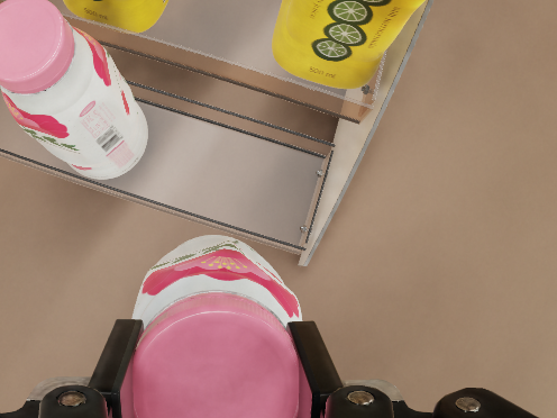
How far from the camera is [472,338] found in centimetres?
41.8

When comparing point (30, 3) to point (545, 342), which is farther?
point (545, 342)

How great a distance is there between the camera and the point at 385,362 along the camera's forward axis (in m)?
0.41

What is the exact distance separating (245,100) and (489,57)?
21.6cm

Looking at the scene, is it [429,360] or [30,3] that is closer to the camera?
[30,3]

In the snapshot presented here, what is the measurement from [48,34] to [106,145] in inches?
4.47

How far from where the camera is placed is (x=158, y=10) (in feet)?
0.96

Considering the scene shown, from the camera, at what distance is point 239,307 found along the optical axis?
0.12 m

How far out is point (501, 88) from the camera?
440 mm

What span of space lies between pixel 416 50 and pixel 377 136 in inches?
3.28

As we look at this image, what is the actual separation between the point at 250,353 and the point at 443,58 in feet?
1.25

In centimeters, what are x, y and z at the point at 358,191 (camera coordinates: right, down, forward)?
(6.1, -1.3, 41.6)

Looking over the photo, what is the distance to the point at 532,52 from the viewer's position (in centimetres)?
44.7

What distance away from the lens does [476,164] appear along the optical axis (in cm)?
43.0

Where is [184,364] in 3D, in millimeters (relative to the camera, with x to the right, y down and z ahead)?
(-20, 34, 115)

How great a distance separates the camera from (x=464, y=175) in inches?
16.85

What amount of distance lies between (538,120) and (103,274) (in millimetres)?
380

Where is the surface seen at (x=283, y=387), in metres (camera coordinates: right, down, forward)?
(0.002, 0.039, 0.118)

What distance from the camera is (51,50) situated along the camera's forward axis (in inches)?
7.81
